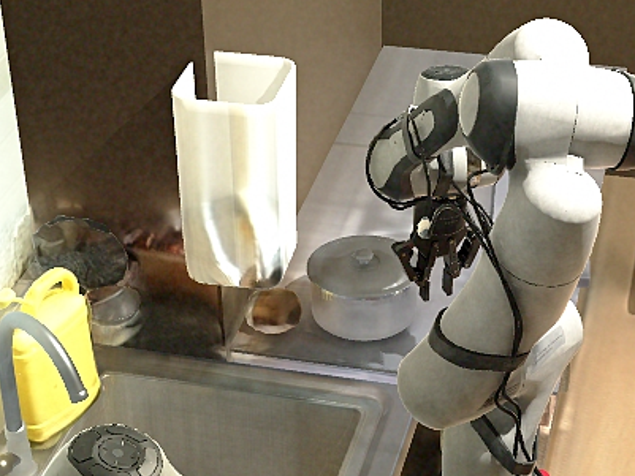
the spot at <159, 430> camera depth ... 2.50 m.
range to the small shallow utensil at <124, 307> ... 2.43 m.
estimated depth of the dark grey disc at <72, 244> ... 2.40 m.
